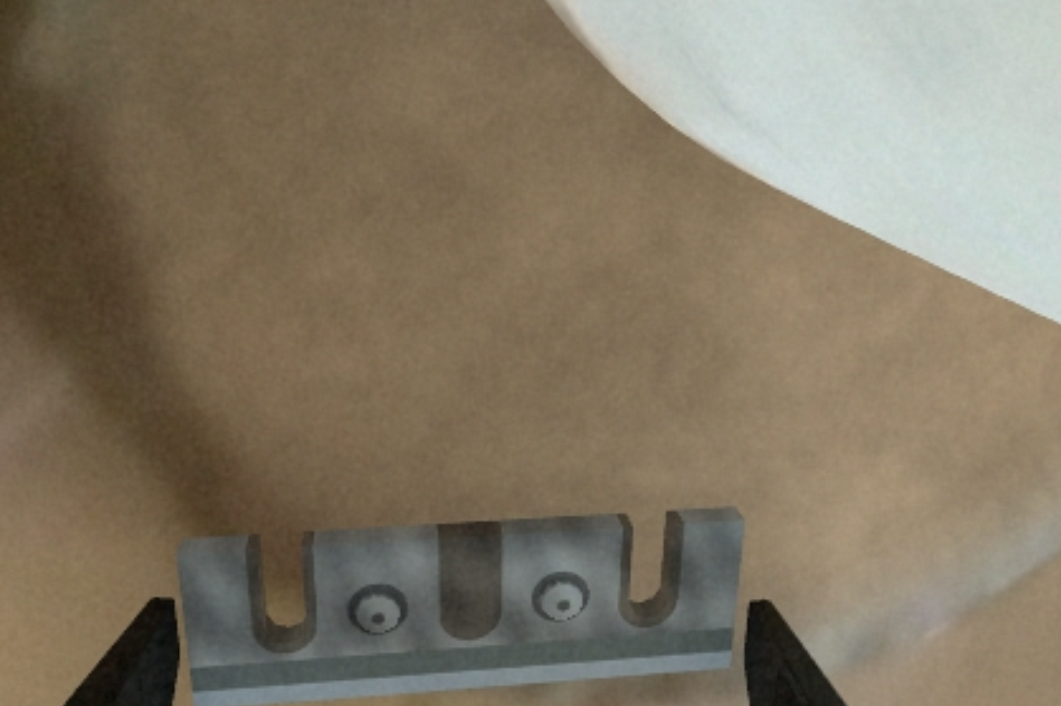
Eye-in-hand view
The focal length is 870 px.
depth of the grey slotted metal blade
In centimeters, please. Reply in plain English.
I'd estimate 13.3 centimetres.
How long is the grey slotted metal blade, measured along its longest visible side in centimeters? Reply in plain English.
8.5 centimetres or so.
